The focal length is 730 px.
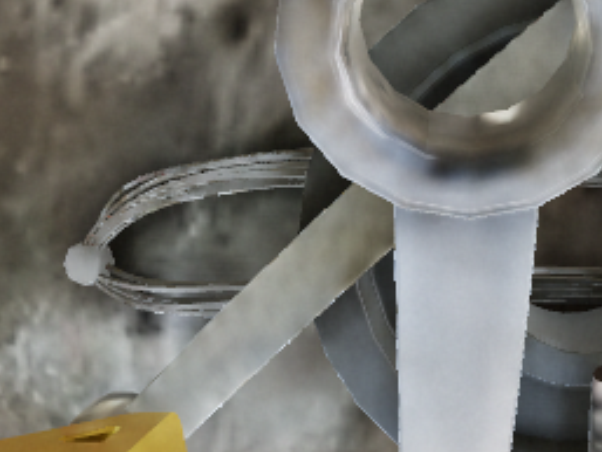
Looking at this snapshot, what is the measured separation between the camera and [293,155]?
18.0 cm

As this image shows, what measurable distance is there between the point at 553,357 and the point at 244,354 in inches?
2.56

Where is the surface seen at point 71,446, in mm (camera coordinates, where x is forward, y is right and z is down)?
(64, -22, 20)

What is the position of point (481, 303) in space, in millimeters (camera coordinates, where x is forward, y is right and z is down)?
(114, 29, 12)

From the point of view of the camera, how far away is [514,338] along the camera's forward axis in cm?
11.7

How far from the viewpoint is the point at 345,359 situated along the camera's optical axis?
157mm

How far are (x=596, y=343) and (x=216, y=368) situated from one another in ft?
0.27

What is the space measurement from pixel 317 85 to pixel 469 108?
0.153ft

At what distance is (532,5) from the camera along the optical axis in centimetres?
13.5

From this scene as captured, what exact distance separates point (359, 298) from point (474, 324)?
0.04 meters

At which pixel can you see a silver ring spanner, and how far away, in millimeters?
(455, 443), 132 millimeters

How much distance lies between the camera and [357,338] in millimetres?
155

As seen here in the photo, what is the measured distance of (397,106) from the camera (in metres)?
0.11

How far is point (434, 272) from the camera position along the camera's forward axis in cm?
11.3

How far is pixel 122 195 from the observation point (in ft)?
0.64
